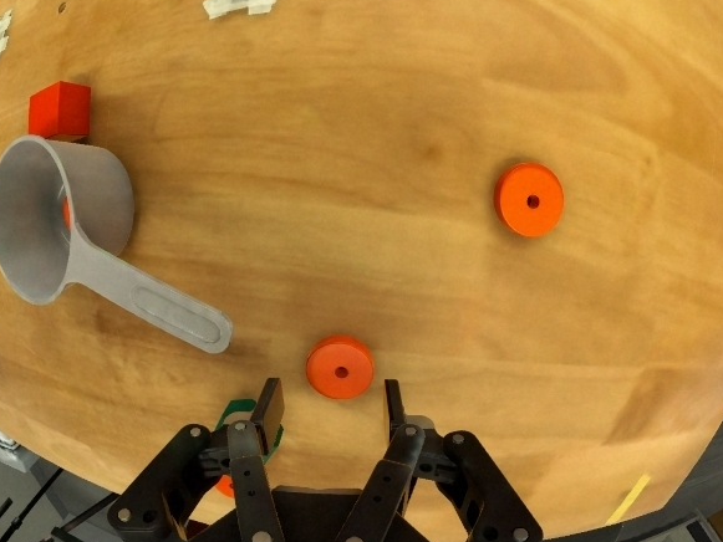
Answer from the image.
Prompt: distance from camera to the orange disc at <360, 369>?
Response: Seen from the camera, the orange disc at <360, 369> lies at a depth of 17.9 centimeters.

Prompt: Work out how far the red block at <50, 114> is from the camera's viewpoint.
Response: The red block at <50, 114> sits 12.3 centimeters from the camera.

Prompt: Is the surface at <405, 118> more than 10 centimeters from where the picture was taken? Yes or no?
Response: Yes.

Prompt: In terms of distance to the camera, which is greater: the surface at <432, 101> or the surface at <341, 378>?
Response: Of the surface at <432, 101> and the surface at <341, 378>, the more remote from the camera is the surface at <341, 378>.

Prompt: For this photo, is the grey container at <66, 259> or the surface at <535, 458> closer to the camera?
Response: Between the grey container at <66, 259> and the surface at <535, 458>, the one closer to the camera is the grey container at <66, 259>.

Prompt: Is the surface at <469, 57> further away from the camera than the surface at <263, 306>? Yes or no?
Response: No.

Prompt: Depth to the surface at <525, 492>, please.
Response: In this image, the depth of the surface at <525, 492> is roughly 22.4 centimeters.

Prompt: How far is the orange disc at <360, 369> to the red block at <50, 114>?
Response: A string stretched from the orange disc at <360, 369> to the red block at <50, 114> would measure 23.3 centimeters.

